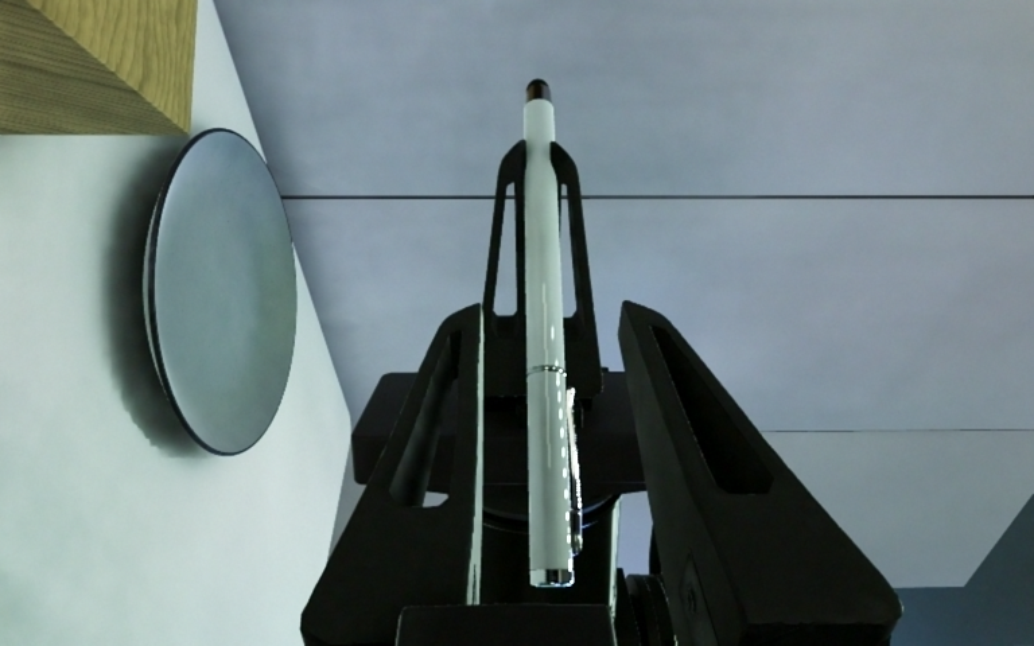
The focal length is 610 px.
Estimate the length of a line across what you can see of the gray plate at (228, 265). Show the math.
Real span ≈ 21.5 cm
Edge pixels: (220, 128), (220, 456)
Apparent span = 456 − 128 = 328 px
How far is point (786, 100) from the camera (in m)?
0.503
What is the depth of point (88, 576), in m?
0.304
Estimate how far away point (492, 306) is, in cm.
17.4
